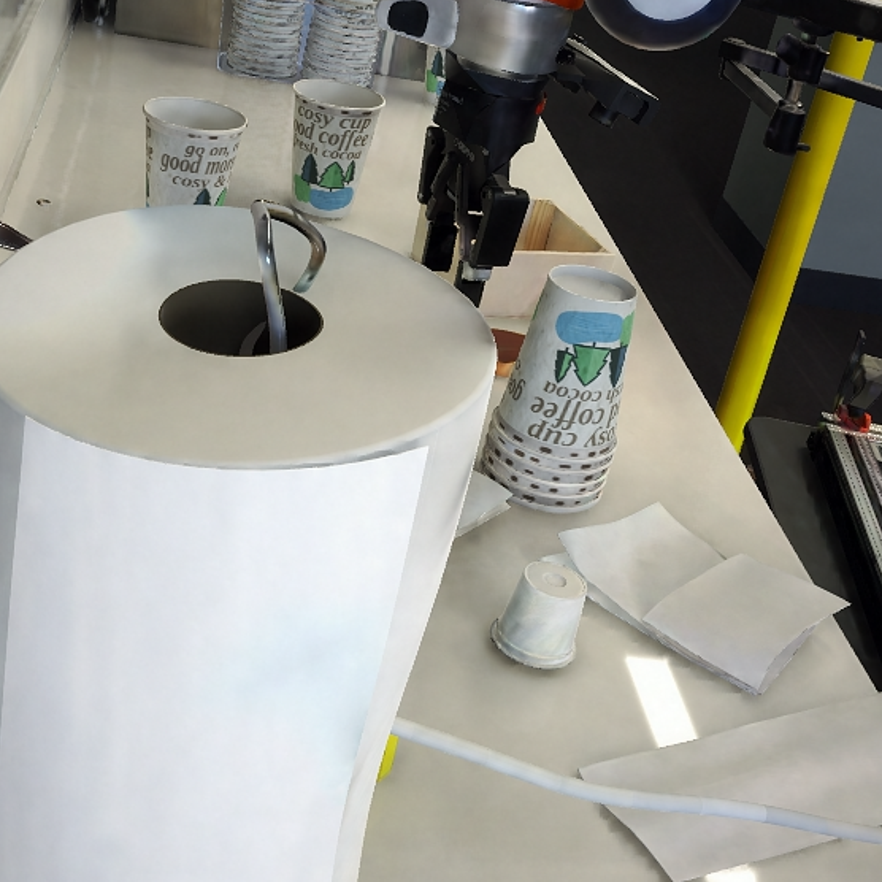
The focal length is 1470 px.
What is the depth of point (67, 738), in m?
0.407
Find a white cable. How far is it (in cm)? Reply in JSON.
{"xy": [483, 757], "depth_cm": 61.6}
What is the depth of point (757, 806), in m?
0.664
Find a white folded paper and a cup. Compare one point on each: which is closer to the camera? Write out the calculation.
White folded paper: at (692, 603), depth ~ 90.0 cm
Cup: at (524, 473), depth ~ 99.5 cm
Depths: 90.0 < 99.5
Closer: white folded paper
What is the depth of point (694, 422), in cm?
116.9
